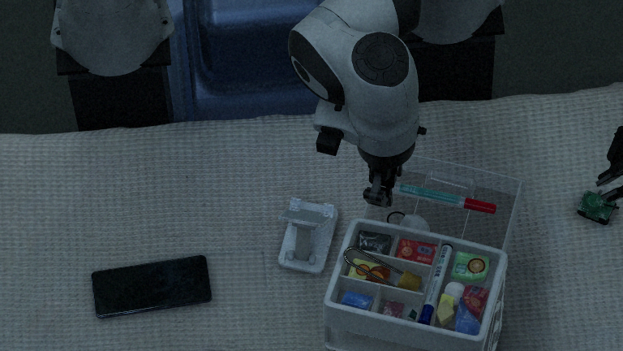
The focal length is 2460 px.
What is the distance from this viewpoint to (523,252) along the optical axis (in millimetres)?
3493

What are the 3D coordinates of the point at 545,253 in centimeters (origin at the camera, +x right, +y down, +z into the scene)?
(33.2, 11.1, 349.1)

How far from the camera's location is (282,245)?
11.484 feet

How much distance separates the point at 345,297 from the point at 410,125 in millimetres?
303

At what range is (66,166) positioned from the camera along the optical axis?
11.762ft

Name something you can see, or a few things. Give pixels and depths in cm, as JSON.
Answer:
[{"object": "green toy", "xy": [601, 214], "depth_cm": 349.8}, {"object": "green candy packet", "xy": [462, 267], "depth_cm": 325.4}, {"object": "yellow brass padlock", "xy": [412, 281], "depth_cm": 324.7}, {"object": "snack packet", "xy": [372, 266], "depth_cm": 324.9}, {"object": "black smartphone", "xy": [178, 290], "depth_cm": 347.0}, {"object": "white phone stand", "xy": [303, 224], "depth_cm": 339.4}]

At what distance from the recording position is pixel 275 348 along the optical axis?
3.428 metres

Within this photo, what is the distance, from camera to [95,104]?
12.228 feet

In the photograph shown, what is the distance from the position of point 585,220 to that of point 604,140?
5.42 inches

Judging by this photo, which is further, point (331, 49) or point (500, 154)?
point (500, 154)

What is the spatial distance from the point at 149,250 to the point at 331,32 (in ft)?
2.126

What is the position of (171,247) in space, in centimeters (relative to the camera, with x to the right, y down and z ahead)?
(-20.0, 10.3, 351.4)

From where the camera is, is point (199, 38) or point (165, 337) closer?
point (165, 337)

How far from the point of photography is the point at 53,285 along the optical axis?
3.487 m

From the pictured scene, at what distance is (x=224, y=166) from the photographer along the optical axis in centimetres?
357.7

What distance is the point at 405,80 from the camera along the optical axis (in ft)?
9.661

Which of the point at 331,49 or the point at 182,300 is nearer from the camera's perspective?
the point at 331,49

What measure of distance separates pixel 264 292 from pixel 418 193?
27.2cm
